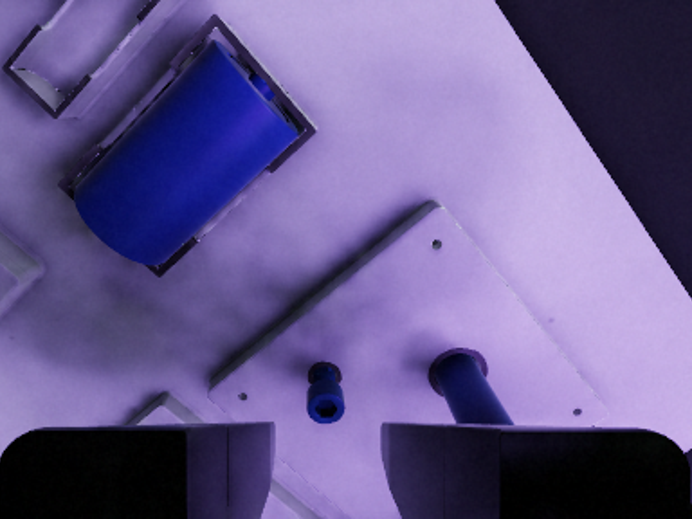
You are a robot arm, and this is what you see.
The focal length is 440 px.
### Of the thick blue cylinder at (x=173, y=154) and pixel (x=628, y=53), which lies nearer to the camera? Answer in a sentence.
I'd say the thick blue cylinder at (x=173, y=154).

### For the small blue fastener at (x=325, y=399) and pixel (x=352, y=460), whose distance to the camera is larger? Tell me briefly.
Looks like pixel (x=352, y=460).

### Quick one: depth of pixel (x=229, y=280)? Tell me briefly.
Somewhere near 156 millimeters.

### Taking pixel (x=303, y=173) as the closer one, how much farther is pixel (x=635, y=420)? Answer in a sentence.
The gap is 45 millimeters.

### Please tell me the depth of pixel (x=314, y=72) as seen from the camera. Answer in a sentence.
Its depth is about 134 millimeters.

